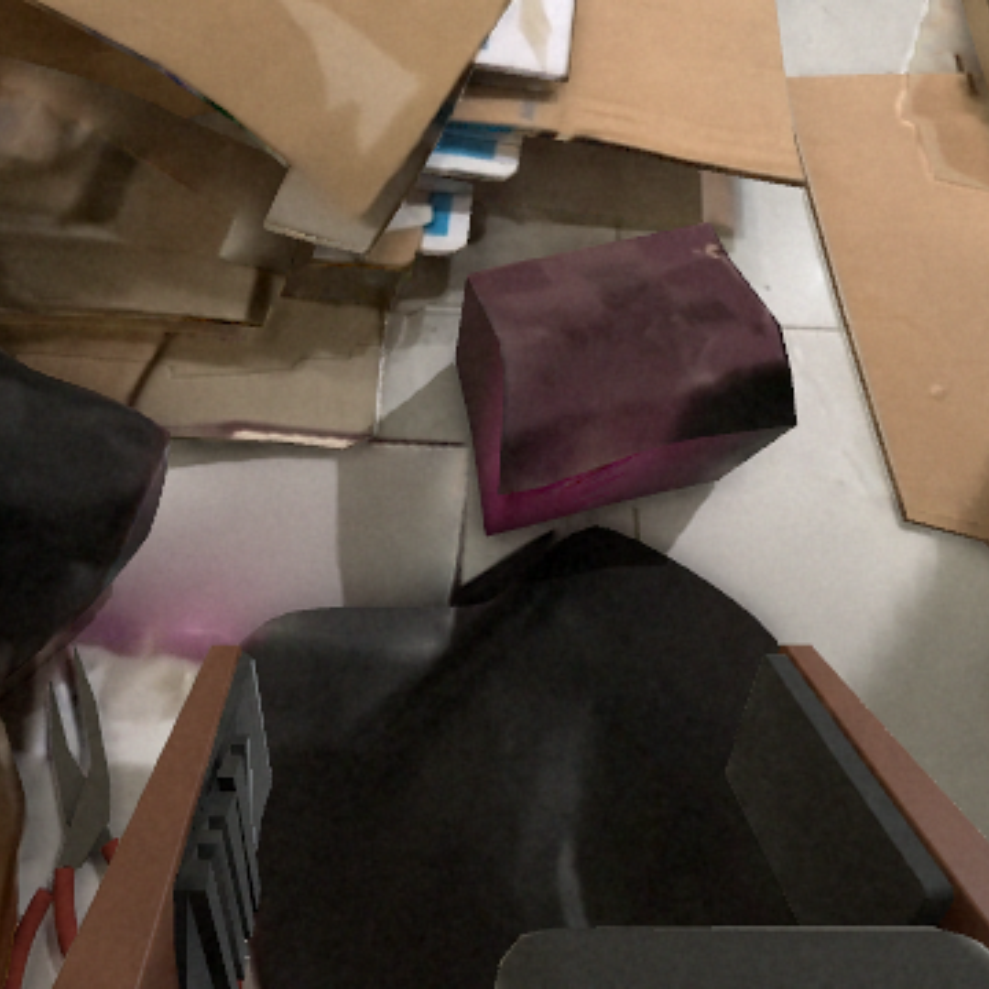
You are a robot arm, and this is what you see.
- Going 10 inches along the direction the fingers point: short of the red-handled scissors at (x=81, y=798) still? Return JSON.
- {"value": false}
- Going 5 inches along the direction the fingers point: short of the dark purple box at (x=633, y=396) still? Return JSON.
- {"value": true}
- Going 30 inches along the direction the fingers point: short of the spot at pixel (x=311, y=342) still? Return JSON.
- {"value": false}
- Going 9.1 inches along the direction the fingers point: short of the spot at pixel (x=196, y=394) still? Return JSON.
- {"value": true}
